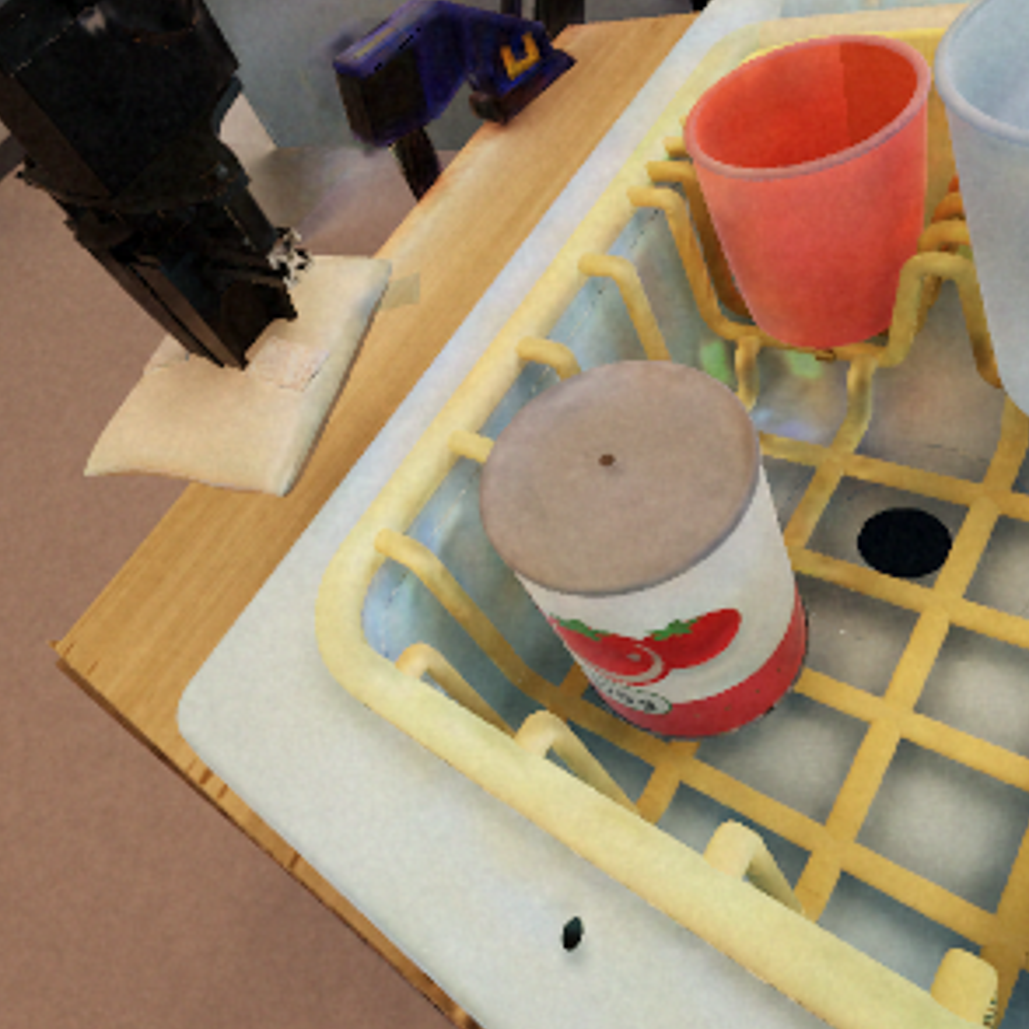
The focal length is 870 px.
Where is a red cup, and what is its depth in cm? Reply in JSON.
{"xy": [775, 183], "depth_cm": 15.8}
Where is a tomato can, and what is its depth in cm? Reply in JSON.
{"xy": [600, 498], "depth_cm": 13.5}
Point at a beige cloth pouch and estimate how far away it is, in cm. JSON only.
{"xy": [215, 425], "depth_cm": 23.3}
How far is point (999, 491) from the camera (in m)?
0.169
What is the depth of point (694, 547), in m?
0.123
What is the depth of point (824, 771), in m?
0.159
